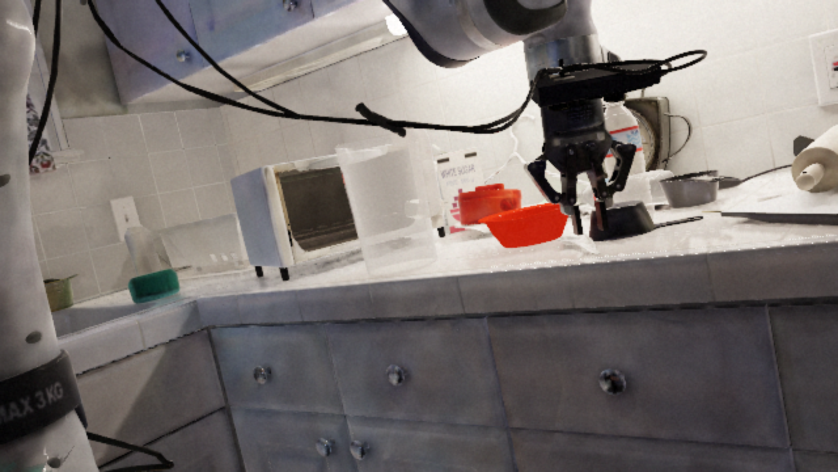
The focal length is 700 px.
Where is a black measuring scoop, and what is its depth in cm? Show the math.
Position in the image: (631, 222)
Edge pixels: (640, 200), (647, 233)
Apparent size = √((647 − 640)² + (233 − 200)²) = 34 px
True size ≈ 4.5 cm
Distance from the camera = focal length × true size / apparent size = 700 × 4.5 / 34 = 92.6 cm
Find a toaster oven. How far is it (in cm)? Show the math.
Position in the image: (290, 219)
Edge pixels: (281, 163), (307, 262)
Apparent size = √((307 − 281)² + (262 − 163)²) = 102 px
True size ≈ 18.1 cm
Distance from the camera = focal length × true size / apparent size = 700 × 18.1 / 102 = 124.2 cm
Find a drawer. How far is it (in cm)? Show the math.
Position in the image: (546, 359)
Edge pixels: (500, 387), (778, 375)
Apparent size = √((778 − 500)² + (387 − 375)²) = 278 px
True size ≈ 32.9 cm
Distance from the camera = focal length × true size / apparent size = 700 × 32.9 / 278 = 82.8 cm
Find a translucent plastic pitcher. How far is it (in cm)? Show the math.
Position in the image: (393, 186)
Edge pixels: (380, 135), (413, 268)
Apparent size = √((413 − 380)² + (268 − 135)²) = 137 px
True size ≈ 20.4 cm
Distance from the camera = focal length × true size / apparent size = 700 × 20.4 / 137 = 104.2 cm
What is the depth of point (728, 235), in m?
0.787
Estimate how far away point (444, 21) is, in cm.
78.7
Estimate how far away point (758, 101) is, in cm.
122.2
